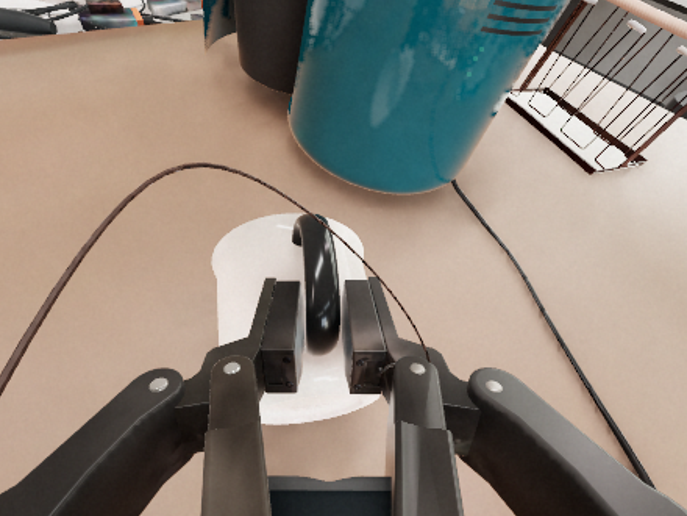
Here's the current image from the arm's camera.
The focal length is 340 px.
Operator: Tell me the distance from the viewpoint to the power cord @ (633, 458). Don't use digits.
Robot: Twenty-eight centimetres.
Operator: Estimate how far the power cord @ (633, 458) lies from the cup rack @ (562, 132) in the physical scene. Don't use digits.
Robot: Fifty centimetres.
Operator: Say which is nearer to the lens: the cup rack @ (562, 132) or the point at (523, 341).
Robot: The point at (523, 341).
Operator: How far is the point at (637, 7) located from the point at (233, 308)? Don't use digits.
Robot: Sixty-eight centimetres.
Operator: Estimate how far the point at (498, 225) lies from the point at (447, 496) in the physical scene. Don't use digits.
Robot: Forty centimetres.
